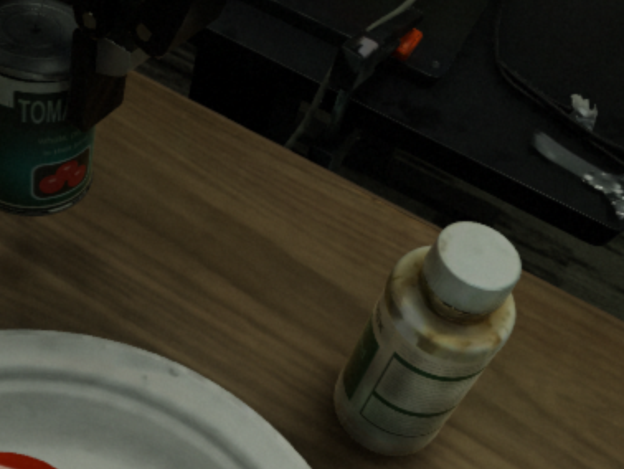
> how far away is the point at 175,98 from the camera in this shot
I'd estimate 42.4 centimetres.
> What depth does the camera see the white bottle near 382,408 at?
I'd estimate 30.4 centimetres.
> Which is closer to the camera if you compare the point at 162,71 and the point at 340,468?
The point at 340,468 is the nearer one.
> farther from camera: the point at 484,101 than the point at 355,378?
yes
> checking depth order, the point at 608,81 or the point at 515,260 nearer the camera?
The nearer one is the point at 515,260.
